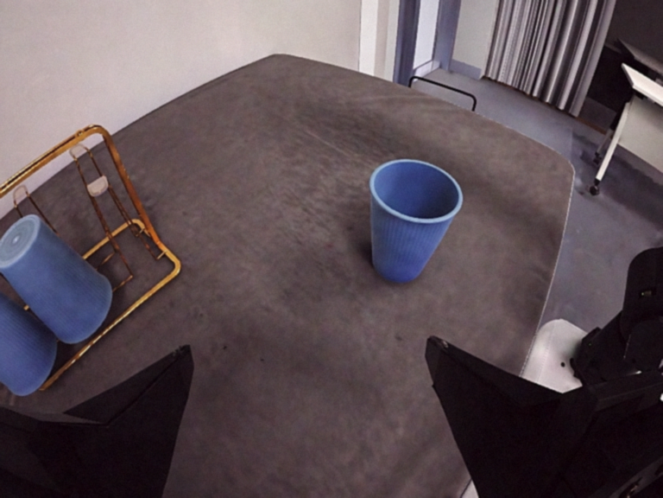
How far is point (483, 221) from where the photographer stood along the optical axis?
41.9cm

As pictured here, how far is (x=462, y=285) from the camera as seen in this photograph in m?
0.36

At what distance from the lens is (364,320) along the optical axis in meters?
0.33

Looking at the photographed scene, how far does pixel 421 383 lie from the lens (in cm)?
28.8

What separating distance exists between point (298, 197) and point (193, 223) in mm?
140

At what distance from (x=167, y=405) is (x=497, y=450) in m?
0.10

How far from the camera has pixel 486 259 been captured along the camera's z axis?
0.38m

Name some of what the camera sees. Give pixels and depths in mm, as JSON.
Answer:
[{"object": "gold cup holder", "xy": [94, 190], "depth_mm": 237}, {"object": "blue cup", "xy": [59, 284], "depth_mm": 222}]

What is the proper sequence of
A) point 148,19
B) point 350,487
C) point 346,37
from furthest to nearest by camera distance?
point 346,37, point 148,19, point 350,487

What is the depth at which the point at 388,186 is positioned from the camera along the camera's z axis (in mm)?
331

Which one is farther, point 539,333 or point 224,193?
point 224,193

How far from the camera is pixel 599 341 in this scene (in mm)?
250

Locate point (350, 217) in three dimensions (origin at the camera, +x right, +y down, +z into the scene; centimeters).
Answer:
(2.3, -3.9, 41.8)

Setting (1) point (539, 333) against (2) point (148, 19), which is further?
(2) point (148, 19)

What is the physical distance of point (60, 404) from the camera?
250mm

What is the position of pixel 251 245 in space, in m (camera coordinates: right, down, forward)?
(-0.092, -0.003, 0.387)

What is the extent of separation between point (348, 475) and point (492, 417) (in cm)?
20.8

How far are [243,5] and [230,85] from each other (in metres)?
0.21
